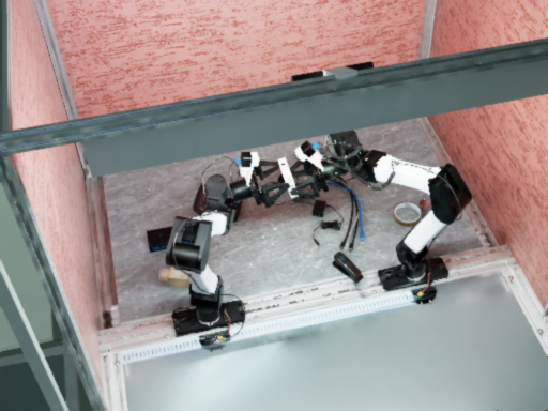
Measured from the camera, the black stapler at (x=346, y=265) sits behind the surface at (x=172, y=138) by 3 feet.
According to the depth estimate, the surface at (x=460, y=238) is 8 feet from the camera.
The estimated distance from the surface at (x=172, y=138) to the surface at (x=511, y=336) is 4 feet.
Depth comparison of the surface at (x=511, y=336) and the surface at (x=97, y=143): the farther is the surface at (x=511, y=336).
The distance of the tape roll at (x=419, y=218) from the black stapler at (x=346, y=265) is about 1 foot.
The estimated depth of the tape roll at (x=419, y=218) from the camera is 8 feet.
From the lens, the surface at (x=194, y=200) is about 9 feet away.
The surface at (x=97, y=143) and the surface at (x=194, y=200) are 4 feet apart.
